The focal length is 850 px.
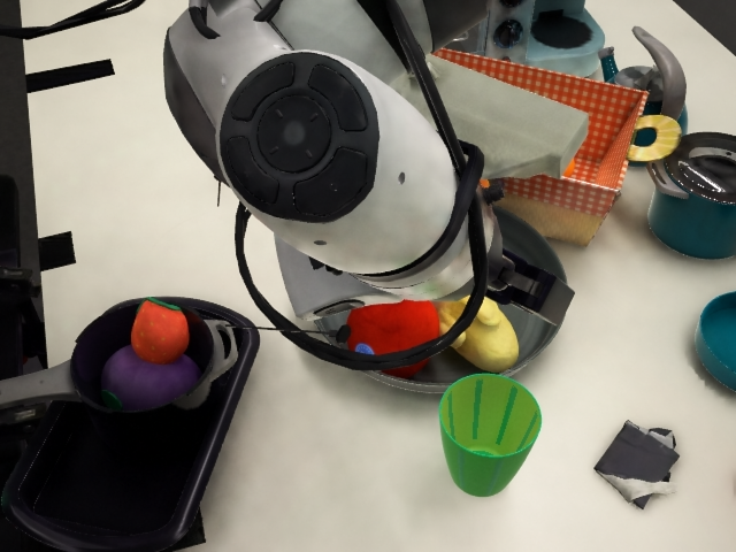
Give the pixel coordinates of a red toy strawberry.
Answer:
[151,334]

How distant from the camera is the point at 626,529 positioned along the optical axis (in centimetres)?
67.0

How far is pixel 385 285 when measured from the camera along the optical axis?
45.1 cm

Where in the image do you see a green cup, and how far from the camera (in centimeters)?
[499,424], 70.0 centimeters

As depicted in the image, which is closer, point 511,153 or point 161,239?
point 511,153

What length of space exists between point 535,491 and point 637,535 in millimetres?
84

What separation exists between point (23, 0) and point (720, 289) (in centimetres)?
103.0

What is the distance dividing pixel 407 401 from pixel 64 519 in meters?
0.298

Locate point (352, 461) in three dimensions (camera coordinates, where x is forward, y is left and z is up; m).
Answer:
(0.712, 0.013, -0.156)

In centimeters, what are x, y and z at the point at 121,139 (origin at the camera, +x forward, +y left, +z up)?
(101.4, 29.5, 16.3)

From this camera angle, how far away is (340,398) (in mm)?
756

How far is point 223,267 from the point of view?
86.8cm

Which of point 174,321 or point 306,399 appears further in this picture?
point 306,399

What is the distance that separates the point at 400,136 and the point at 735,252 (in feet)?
2.086

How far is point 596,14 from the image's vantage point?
121.6 centimetres

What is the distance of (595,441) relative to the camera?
72.6 cm

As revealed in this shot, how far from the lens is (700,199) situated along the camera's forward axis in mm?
820

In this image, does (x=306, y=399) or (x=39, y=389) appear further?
(x=306, y=399)

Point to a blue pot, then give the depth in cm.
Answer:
(694, 238), 85.6 cm

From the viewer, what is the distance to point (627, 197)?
0.943 metres
